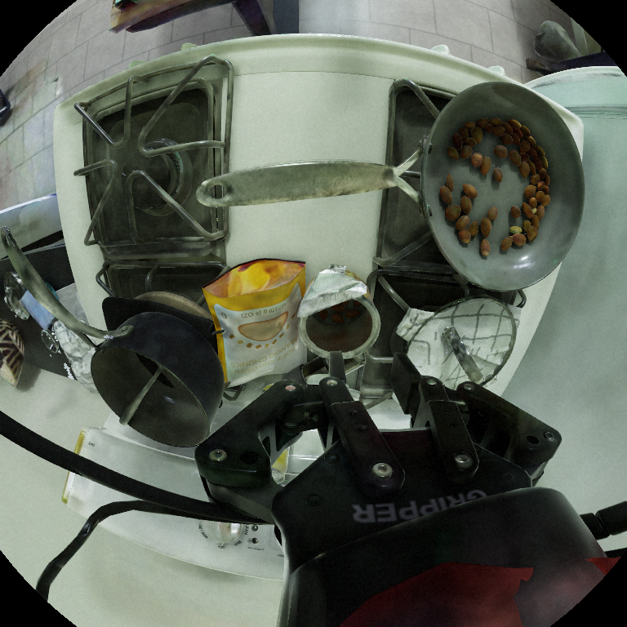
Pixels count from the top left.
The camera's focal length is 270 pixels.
### What left-right and up-down translation of the end effector aligns it with the dark cooking pot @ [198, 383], leaving depth alone?
left by 5.9 inches, then down by 2.2 inches

### What left-right and up-down translation of the end effector aligns it with the stove grate @ [416, 268], leaving depth alone?
right by 3.4 inches, then up by 2.0 inches

### What left-right and up-down translation of the end effector aligns it with the grey frying pan @ [491, 193], leaving depth alone?
right by 5.9 inches, then up by 5.4 inches

